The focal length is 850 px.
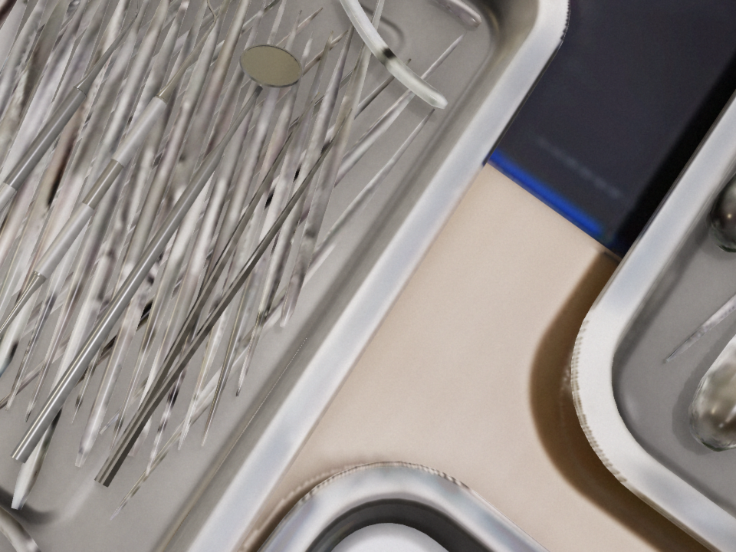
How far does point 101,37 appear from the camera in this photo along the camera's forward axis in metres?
0.312

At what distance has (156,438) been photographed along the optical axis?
264 mm

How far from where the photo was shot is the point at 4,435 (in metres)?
0.266

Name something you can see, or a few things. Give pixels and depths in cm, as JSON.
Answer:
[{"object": "silver mouth mirror", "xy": [59, 393], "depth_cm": 25.7}, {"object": "silver dental probe", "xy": [164, 97], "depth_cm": 29.2}, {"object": "thin steel instrument", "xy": [212, 84], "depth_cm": 30.0}]

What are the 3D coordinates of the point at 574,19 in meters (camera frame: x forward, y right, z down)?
(0.341, 0.083, -0.104)

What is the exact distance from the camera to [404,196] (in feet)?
0.999

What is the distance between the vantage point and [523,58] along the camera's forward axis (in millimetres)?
298

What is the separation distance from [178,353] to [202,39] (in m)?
0.114

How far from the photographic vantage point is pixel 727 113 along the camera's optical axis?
0.305 m

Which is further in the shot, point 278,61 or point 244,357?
point 278,61

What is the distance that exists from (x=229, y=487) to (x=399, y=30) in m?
0.185

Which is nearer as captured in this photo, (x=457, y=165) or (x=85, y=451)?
(x=85, y=451)

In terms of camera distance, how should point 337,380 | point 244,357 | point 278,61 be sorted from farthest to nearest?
point 278,61, point 244,357, point 337,380

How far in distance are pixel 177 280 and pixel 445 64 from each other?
13.3 centimetres

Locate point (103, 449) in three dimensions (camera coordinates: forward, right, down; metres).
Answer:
(0.268, -0.084, 0.055)

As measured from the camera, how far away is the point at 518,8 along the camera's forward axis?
320 mm

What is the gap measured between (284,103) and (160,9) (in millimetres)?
58

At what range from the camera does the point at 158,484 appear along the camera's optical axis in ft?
0.878
